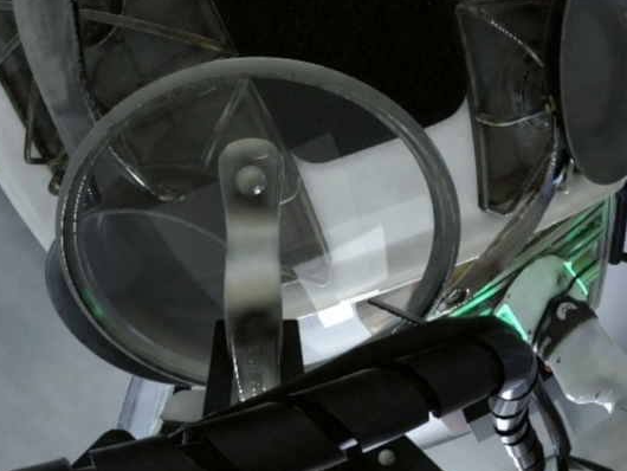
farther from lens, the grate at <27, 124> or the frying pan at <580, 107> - The frying pan
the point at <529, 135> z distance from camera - 28.8 cm
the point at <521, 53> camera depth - 23.9 cm
